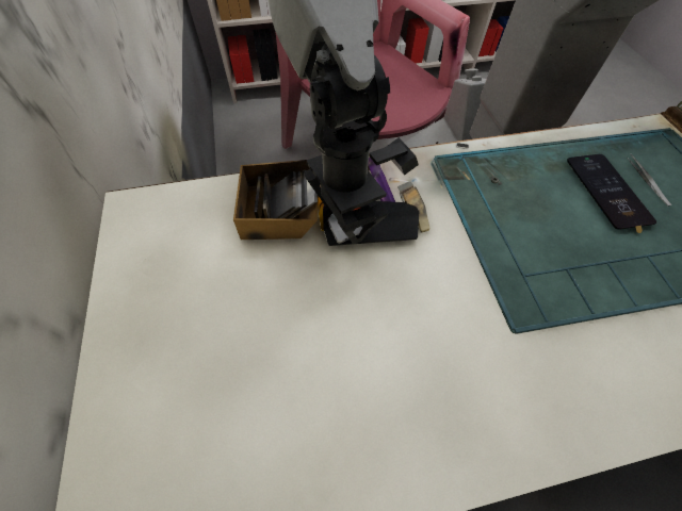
> How do the metal tweezers located at (x=646, y=174) and the teal mat located at (x=579, y=260) compare, which is closer to the camera?
[A] the teal mat
[B] the metal tweezers
[A]
> what depth is point (x=480, y=197) at
[A] 62 centimeters
[B] 38 centimeters
[A]
> Next, the distance between point (x=96, y=117) and the metal tweezers located at (x=646, y=174).
[A] 97 centimeters
[B] 278 centimeters
[C] 164 centimeters
[A]
> what depth is point (x=241, y=93) at
[A] 155 centimeters
[B] 218 centimeters
[C] 110 centimeters
[D] 307 centimeters
[B]
> Is point (x=587, y=509) less than 200 centimeters out from the lens?
[A] Yes
[B] No
[A]
> Which object, point (x=131, y=118) or point (x=646, y=289), has more distance to the camera?
[A] point (x=646, y=289)
[B] point (x=131, y=118)
[B]
> What distance is point (x=45, y=256) from the camera at?
[A] 122 centimeters
[B] 201 centimeters
[C] 44 centimeters
[D] 73 centimeters
[C]
> Is point (x=96, y=117) less than 100 centimeters out from the lens?
[A] Yes
[B] No
[A]
